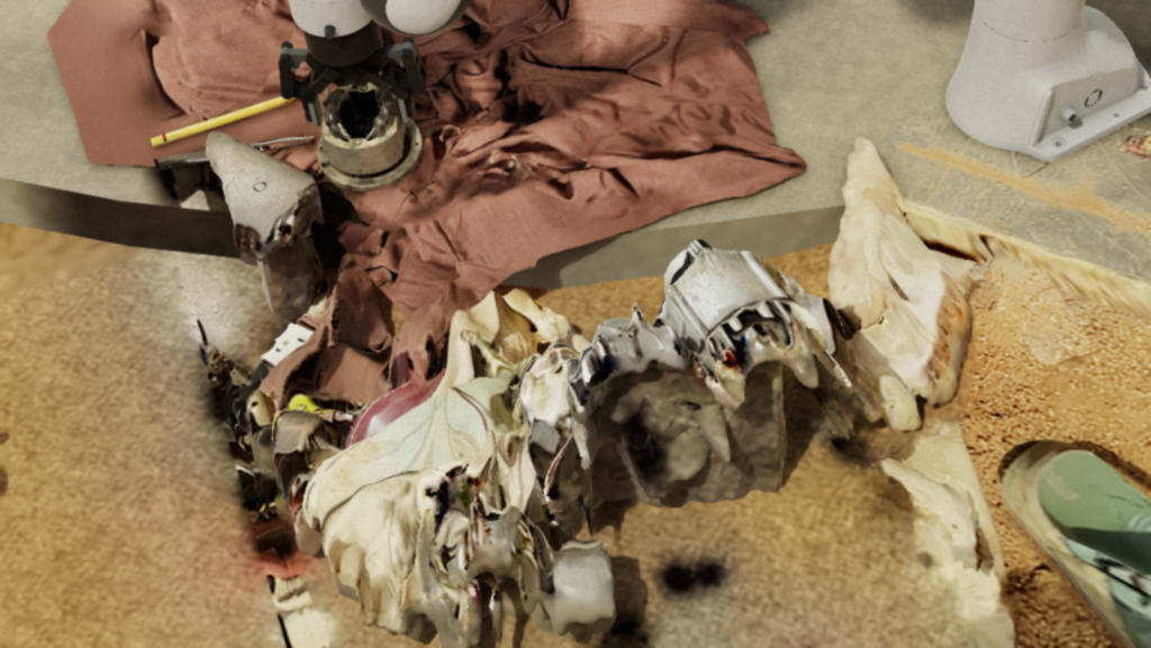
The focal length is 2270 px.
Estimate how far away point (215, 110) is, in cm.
244.8
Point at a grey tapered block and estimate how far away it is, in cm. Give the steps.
Pixel: (269, 227)
Opposite edges: (226, 200), (306, 173)
Size in pixels = sqrt((306 - 226)^2 + (200 - 173)^2) = 84 px
Real size: about 8.5 cm
Depth = focal length * real size / size in pixels = 2270 * 8.5 / 84 = 229.7 cm
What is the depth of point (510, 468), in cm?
214.3
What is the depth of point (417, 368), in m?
2.232
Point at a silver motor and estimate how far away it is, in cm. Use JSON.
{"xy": [767, 329], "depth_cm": 203.9}
